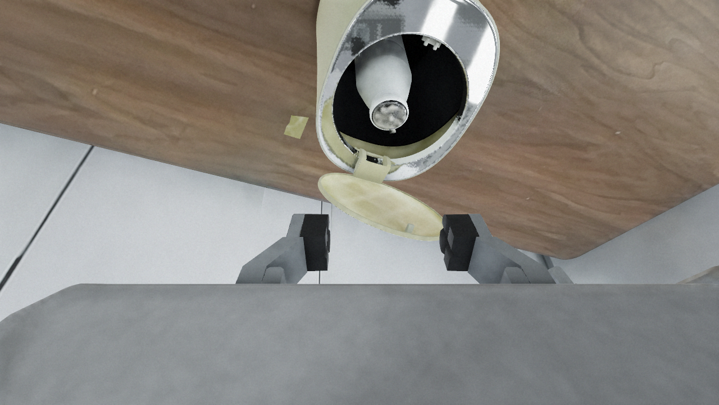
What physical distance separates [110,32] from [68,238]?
27.6 cm

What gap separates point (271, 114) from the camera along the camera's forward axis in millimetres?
428

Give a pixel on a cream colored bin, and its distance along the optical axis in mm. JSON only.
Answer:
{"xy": [366, 193], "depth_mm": 245}

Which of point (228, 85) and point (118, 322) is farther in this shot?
point (228, 85)

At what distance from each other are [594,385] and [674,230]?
31.41 inches

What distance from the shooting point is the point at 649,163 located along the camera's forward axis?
537mm

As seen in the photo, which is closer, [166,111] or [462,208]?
[166,111]

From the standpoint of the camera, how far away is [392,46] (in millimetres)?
286

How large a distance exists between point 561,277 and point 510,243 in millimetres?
482

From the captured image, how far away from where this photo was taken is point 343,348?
2.96 inches

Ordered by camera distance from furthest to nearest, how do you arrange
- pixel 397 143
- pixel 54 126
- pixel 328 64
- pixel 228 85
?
pixel 54 126, pixel 228 85, pixel 397 143, pixel 328 64

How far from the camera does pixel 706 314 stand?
83 millimetres

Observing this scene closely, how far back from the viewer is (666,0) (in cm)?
34.1

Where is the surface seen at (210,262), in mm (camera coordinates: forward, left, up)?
(518, 232, -93)

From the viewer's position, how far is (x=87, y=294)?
8.8 cm

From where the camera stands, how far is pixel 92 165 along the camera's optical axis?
510mm

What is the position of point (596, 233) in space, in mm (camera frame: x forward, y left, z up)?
(704, -503, -66)
